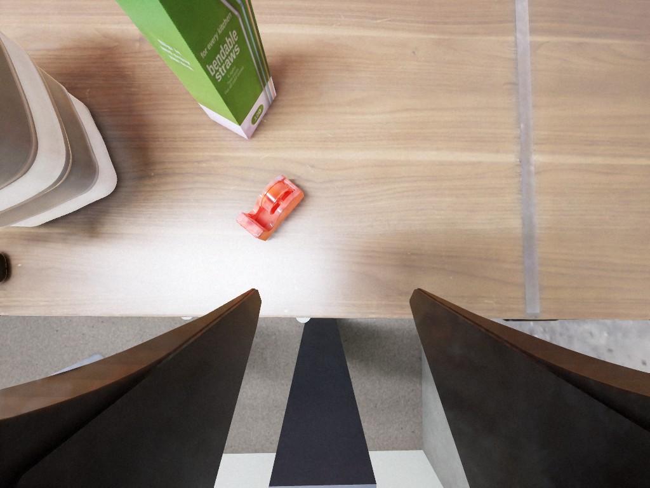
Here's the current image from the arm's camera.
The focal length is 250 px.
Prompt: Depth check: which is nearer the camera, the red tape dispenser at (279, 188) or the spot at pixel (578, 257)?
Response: The red tape dispenser at (279, 188)

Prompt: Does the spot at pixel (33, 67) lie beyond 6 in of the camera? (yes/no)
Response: Yes

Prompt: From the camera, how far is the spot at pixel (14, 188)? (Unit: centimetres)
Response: About 22.3 cm

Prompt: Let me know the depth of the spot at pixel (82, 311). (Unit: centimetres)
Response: About 32.0 cm

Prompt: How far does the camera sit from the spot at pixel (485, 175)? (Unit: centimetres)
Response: About 33.8 cm

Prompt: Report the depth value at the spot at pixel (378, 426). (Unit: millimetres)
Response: About 1167 mm

